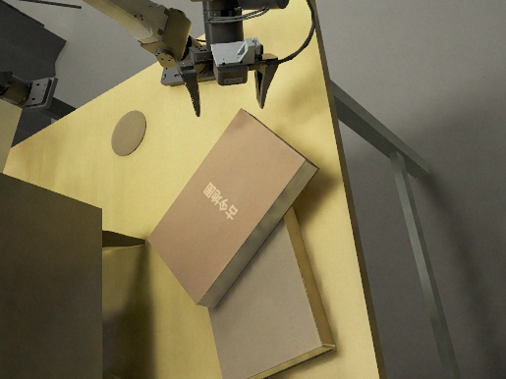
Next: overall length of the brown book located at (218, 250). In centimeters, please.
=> I'd guess 26.8cm.
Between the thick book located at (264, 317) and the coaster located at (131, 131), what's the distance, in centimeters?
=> Roughly 54.6cm.
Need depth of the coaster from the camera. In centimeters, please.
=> Somewhere near 124.9cm.
